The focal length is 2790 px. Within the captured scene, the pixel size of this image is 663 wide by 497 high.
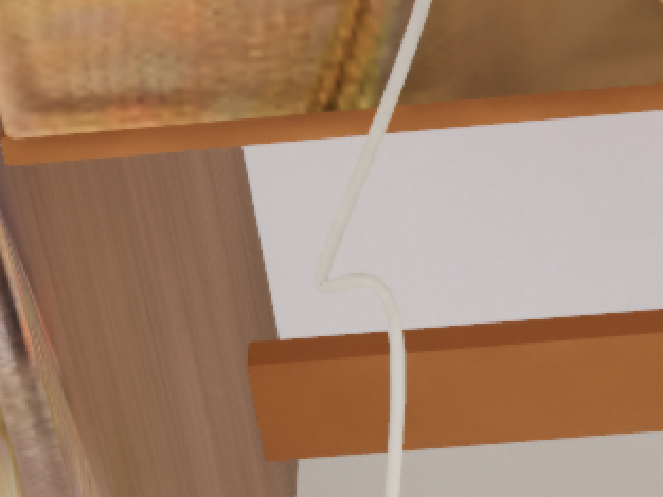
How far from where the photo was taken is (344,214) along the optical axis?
902mm

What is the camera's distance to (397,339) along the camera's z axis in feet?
2.987

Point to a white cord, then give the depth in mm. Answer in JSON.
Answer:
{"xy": [384, 292], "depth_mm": 901}

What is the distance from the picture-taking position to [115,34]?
90.1 cm

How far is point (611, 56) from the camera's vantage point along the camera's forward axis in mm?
900

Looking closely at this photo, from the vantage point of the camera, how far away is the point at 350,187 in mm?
897

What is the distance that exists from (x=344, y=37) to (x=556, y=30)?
6.8cm

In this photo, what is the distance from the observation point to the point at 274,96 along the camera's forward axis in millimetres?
914

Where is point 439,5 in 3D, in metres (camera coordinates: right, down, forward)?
(0.034, -0.078, 0.890)

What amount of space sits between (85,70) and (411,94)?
10.6 centimetres

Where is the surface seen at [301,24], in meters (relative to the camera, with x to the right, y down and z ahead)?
(-0.009, -0.072, 0.896)

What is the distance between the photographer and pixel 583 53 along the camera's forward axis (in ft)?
2.953

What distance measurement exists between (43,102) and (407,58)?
0.420ft

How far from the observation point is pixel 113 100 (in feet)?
3.007
